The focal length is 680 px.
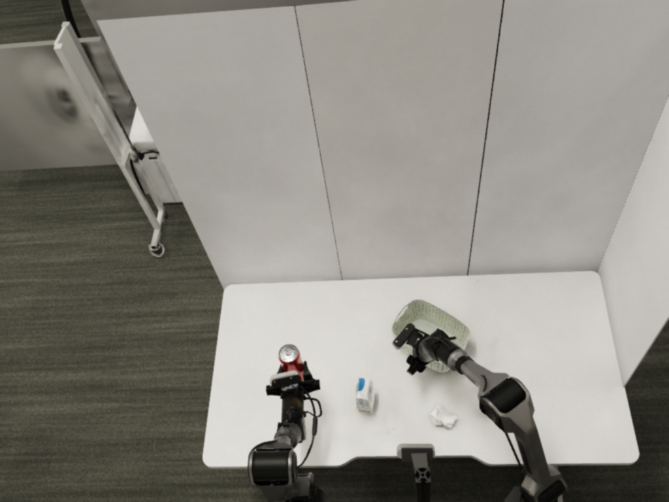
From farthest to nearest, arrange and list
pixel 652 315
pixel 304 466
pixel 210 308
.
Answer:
pixel 210 308 → pixel 304 466 → pixel 652 315

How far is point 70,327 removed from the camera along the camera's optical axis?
3089 millimetres

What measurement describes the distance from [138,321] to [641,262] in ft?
7.11

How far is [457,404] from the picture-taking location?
1.92m

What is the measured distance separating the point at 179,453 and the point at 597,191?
187.7 cm

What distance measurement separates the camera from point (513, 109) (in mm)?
1540

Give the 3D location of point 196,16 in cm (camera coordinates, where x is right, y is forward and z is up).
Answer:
(-27.4, 134.2, 46.6)

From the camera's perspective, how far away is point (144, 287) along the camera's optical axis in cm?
316.3

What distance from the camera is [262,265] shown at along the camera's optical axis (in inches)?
84.06

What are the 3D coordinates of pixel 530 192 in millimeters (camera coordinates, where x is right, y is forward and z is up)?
(521, 1794, 155)

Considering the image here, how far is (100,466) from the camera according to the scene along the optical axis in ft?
8.91

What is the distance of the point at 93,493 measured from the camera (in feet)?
8.73

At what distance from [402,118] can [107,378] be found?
1970 mm

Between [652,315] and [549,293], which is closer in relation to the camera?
[652,315]

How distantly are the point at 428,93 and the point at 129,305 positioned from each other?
2.08 metres

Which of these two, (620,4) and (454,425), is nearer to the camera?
(620,4)

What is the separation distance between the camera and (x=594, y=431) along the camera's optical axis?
1.84 metres
